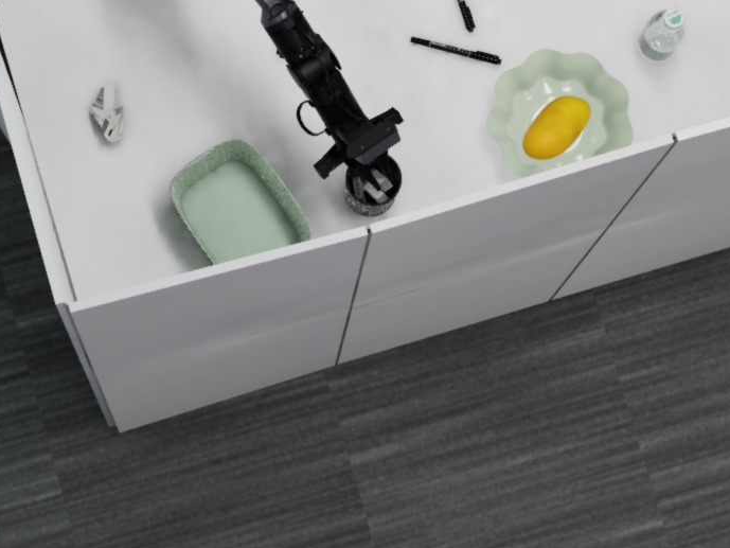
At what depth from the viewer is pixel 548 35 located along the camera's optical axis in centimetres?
427.0

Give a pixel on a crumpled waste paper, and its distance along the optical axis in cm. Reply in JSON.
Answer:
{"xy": [114, 120], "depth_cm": 419.4}

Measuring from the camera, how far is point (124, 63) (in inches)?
166.49

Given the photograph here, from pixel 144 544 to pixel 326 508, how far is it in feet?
1.065

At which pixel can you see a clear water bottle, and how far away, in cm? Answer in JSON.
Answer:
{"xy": [662, 49], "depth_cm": 417.4}

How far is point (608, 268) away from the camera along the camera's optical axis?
473.1 centimetres

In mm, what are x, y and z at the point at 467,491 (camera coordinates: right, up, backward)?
(181, -382, -4906)

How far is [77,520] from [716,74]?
140.2 cm

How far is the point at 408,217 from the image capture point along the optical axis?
11.496 feet

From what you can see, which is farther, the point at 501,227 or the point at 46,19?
the point at 46,19

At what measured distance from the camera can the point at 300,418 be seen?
4910 mm

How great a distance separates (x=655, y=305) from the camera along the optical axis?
497.3 cm

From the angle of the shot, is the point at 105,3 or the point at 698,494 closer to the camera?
the point at 105,3

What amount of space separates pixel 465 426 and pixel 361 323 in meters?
0.567

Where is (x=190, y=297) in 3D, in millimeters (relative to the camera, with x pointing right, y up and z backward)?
(-226, -30, -3607)

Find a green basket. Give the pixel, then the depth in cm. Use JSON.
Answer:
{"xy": [220, 215], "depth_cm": 419.8}

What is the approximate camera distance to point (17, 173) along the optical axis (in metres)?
4.949

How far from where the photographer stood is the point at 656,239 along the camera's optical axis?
451.1 centimetres

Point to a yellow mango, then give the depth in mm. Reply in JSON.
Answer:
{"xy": [552, 142], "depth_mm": 4187}

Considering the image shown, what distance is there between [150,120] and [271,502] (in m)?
0.934

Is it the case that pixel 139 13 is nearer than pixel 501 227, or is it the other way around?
pixel 501 227
